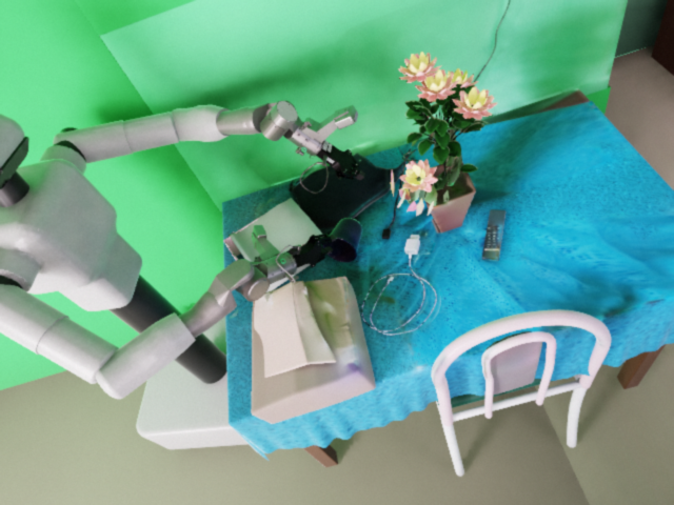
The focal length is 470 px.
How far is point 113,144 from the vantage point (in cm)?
122.1

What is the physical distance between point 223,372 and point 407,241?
2.983ft

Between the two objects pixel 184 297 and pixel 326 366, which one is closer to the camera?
pixel 326 366

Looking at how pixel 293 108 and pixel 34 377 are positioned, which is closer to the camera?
pixel 293 108

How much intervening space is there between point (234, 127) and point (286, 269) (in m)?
0.385

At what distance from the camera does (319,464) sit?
1.753 m

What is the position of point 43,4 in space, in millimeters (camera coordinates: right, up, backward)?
(-681, 576, -1090)

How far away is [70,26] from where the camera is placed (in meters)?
1.136

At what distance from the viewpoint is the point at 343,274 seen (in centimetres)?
131.5

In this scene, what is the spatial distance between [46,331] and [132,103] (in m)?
0.695

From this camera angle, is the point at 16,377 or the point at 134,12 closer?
the point at 134,12

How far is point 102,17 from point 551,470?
1.862 metres

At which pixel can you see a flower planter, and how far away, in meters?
(454, 199), 1.175 meters

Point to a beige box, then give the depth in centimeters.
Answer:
(310, 374), 105.0 centimeters

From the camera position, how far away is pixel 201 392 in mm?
1750

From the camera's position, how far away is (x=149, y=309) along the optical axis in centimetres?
137.6

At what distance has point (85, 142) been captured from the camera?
1200mm

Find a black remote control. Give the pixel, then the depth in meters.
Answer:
(495,223), 1.266 meters

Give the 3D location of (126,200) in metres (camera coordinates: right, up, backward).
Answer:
(-0.704, 0.175, -1.573)

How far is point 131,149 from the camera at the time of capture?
125.0cm
